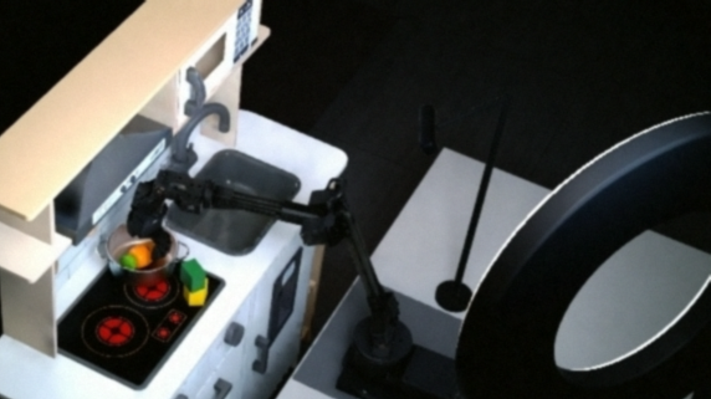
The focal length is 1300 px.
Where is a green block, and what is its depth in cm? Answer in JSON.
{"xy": [194, 277], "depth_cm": 212.2}
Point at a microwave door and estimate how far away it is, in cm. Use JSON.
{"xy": [230, 51], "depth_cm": 217.9}
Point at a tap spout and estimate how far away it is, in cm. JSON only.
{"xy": [179, 143], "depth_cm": 232.6}
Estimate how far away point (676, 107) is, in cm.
360.1
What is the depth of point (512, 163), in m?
3.37
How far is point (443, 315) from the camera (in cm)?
238.8
